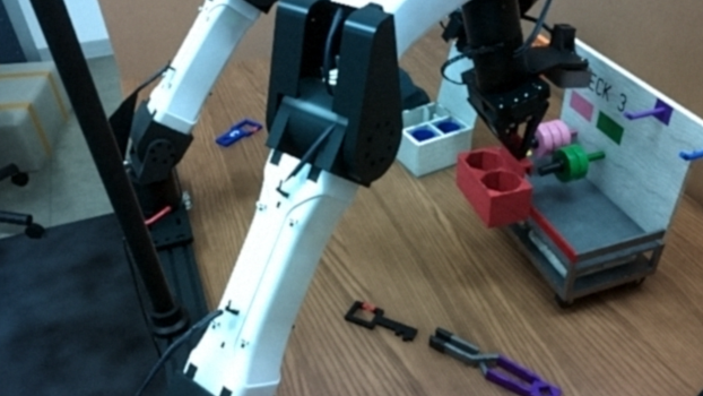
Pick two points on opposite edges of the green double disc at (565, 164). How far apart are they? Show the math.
True size ≈ 4.6 cm
Endpoints: (562, 147), (569, 182)
Size in the image = √((569 − 562)² + (182 − 147)²) = 36 px
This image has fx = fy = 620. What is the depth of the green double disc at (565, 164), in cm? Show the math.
Distance from the camera = focal length × true size ÷ size in the image = 620 × 4.6 ÷ 36 = 79.2 cm
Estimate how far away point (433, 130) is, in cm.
101.8
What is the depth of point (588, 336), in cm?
75.5
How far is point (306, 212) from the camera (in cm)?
46.8
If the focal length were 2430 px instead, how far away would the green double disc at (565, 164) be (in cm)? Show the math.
Distance from the camera = focal length × true size ÷ size in the image = 2430 × 4.6 ÷ 36 = 310.5 cm
